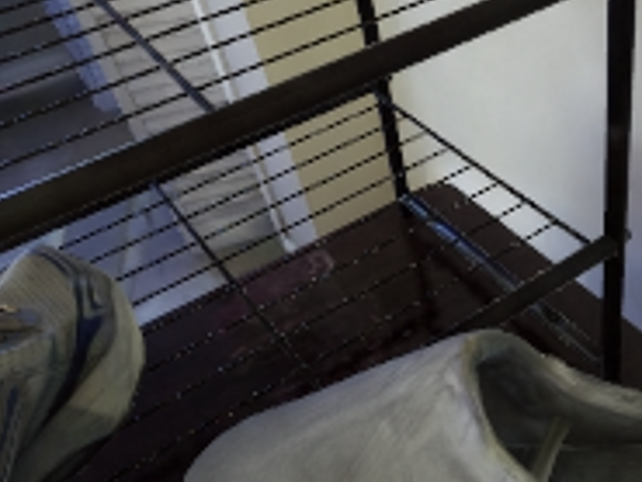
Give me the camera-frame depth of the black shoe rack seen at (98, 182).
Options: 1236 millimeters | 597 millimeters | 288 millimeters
288 millimeters
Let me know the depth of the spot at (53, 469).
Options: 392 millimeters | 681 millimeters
392 millimeters
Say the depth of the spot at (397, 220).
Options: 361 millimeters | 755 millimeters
755 millimeters
